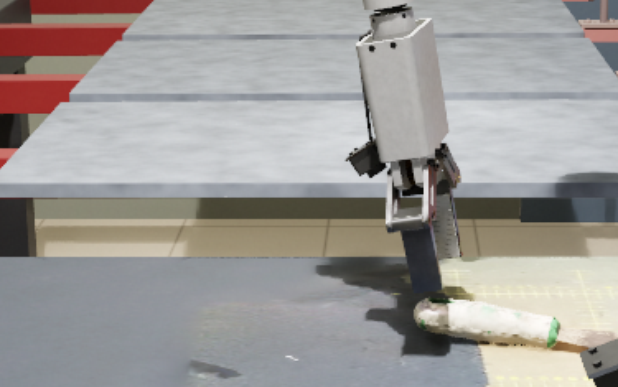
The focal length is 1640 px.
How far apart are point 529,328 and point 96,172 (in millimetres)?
724

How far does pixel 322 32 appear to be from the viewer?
2.788 metres

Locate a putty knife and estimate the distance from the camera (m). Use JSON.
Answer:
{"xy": [518, 323], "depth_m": 1.298}

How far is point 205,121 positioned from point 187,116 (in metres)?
0.041

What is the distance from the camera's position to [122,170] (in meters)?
1.878

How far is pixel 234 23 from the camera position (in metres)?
2.886

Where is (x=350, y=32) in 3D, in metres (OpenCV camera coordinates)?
(0.070, -0.274, 2.784)

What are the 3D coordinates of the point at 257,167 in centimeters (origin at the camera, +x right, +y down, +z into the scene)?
(-5.9, -3.0, 188.4)

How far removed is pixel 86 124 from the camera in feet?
6.944

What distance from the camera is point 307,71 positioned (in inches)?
96.25

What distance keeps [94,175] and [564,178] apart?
527 millimetres

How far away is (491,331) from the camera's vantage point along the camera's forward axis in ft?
4.266

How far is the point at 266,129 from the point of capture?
2.074m

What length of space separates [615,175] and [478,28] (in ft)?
3.309

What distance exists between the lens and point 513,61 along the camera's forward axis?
2498 millimetres
